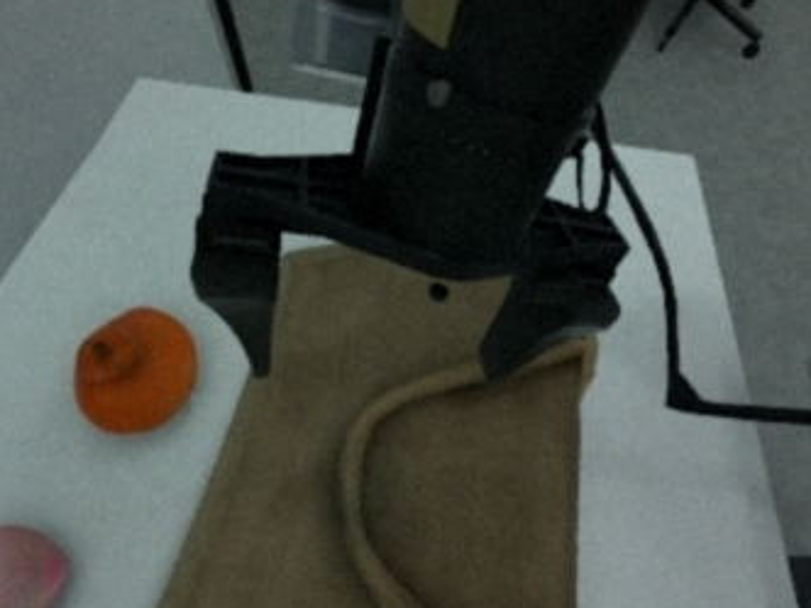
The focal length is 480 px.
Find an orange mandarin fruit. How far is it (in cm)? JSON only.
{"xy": [125, 389], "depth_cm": 31.8}
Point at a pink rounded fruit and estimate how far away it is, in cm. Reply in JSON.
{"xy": [10, 582], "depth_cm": 26.9}
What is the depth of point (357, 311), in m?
0.376
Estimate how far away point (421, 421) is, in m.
0.316
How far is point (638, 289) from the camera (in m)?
0.452
